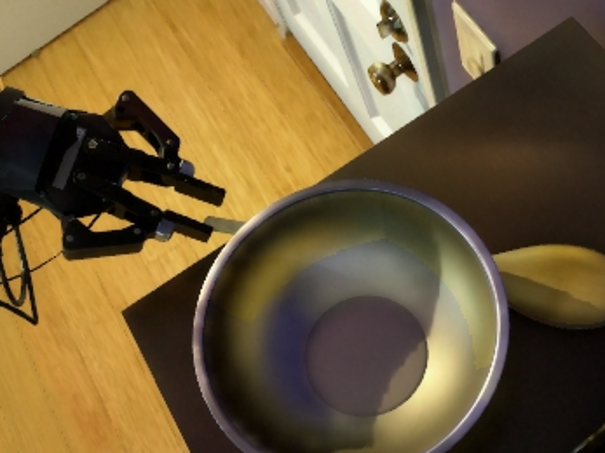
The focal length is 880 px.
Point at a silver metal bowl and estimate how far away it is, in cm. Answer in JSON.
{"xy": [377, 366], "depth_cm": 60.5}
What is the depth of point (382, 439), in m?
0.577
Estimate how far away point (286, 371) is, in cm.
61.9
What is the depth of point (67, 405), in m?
2.378
